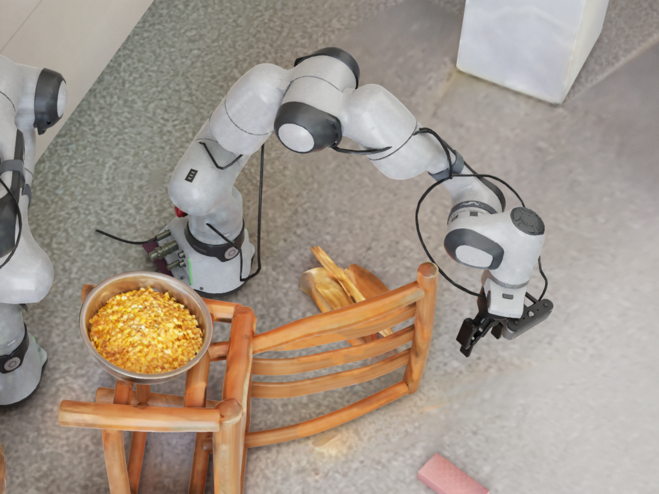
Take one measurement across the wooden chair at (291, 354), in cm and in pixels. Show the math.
Real size ≈ 68.8 cm
Opposite edges: (105, 464), (438, 269)
Size in the image = √((438 − 105)² + (464 − 269)²) = 386 px
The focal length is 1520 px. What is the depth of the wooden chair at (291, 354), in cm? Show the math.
Depth = focal length × real size / size in the image = 1520 × 68.8 / 386 = 270.9 cm
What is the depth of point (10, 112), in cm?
261.3
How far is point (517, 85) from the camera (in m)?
3.61
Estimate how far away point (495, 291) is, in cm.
285.0
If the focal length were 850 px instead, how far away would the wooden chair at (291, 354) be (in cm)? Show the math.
Depth = focal length × real size / size in the image = 850 × 68.8 / 386 = 151.5 cm
